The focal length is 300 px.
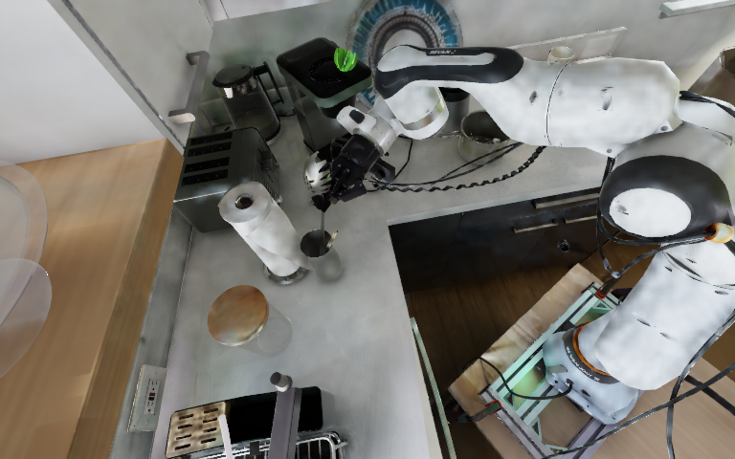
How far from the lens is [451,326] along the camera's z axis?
1.62 m

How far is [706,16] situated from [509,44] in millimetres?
864

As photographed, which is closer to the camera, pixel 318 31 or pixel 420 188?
pixel 420 188

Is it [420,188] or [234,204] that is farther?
[420,188]

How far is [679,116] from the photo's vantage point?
1.138ft

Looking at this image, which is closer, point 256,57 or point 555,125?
point 555,125

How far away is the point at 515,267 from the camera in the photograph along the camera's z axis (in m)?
1.54

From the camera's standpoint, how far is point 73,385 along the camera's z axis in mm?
241

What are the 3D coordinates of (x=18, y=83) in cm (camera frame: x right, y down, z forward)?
(-37.7, -15.8, 32.0)

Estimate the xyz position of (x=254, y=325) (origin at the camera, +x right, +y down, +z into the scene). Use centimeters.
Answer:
(-22.3, 18.9, 58.1)

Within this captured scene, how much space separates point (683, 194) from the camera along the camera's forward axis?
30.1 centimetres

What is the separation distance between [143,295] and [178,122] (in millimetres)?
254

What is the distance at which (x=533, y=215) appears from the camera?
1113 mm

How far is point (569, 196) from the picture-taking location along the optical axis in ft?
3.40

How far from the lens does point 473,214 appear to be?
1030 mm

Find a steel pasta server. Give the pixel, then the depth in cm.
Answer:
(309, 174), 54.5 cm

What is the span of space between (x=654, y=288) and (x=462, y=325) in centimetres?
125.6

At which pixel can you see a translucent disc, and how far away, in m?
[22, 324], 0.266 m

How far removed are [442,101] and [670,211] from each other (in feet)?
1.27

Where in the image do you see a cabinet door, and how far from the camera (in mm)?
(514, 235), 1228 mm
